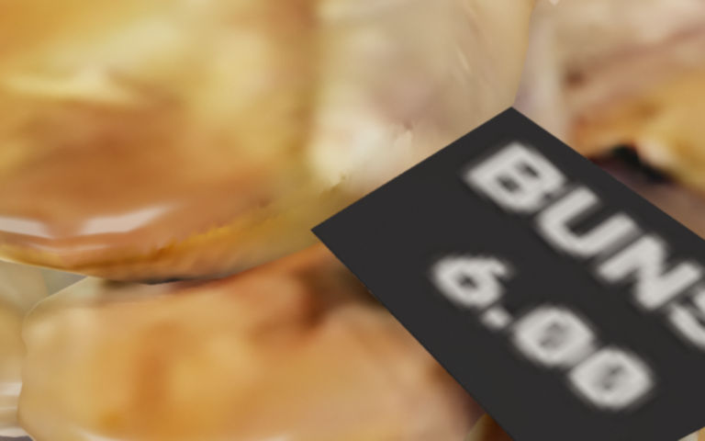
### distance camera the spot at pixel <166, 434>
21.4 inches

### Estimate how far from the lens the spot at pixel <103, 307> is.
22.1 inches

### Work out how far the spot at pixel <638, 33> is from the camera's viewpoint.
25.0 inches

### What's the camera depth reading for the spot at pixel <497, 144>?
22.6 inches

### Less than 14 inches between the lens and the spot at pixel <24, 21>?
no

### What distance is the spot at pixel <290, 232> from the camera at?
22.5 inches

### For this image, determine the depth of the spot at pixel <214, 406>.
21.5 inches

